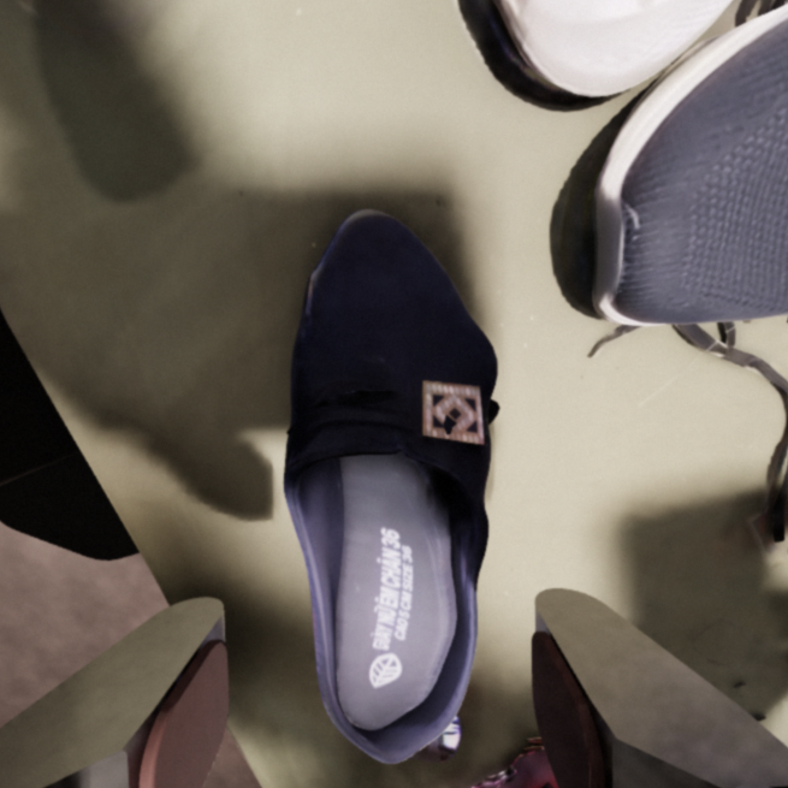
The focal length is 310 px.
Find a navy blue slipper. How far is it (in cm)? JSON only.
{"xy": [424, 527], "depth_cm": 14.5}
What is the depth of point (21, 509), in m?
0.48
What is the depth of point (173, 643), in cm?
8.2
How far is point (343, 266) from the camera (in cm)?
12.6
